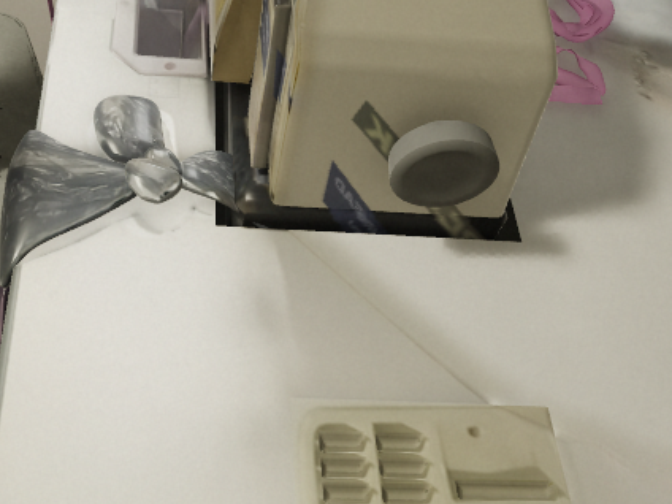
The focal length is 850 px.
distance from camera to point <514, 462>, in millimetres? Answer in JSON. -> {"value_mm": 493}
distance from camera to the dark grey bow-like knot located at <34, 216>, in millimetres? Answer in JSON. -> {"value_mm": 503}
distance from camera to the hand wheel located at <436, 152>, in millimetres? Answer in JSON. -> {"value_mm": 475}
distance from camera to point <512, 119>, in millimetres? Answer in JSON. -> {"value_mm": 511}
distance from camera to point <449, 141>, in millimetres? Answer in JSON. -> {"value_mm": 471}
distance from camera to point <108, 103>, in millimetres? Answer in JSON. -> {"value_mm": 556}
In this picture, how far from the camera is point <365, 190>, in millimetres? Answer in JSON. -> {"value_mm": 543}
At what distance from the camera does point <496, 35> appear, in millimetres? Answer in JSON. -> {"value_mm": 470}
